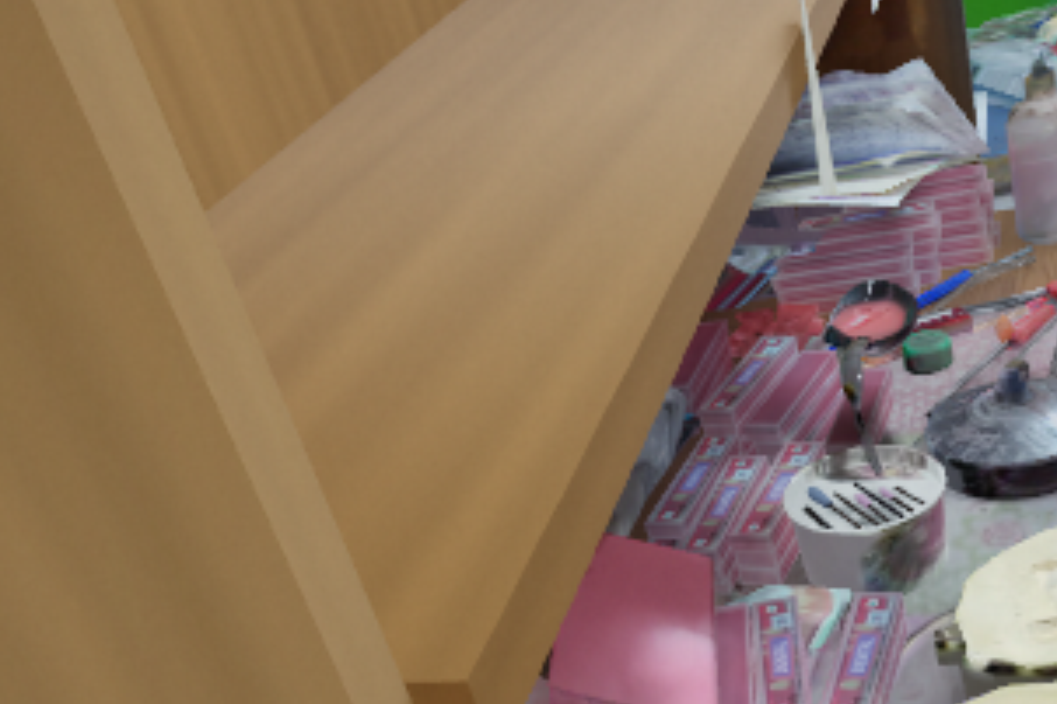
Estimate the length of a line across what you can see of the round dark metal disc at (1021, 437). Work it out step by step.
Real span ≈ 6.9 cm
Edges: (991, 382), (1053, 493)
Span in the image = √((1053 − 991)² + (493 − 382)²) = 127 px
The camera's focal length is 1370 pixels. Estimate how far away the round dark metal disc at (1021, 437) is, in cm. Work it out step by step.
Depth = focal length × real span ÷ span in the image = 1370 × 6.9 ÷ 127 = 74.4 cm
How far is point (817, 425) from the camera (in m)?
0.817
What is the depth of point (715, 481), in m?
0.753
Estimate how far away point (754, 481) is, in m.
0.745
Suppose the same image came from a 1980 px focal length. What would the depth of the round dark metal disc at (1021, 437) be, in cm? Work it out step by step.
Depth = focal length × real span ÷ span in the image = 1980 × 6.9 ÷ 127 = 107.6 cm
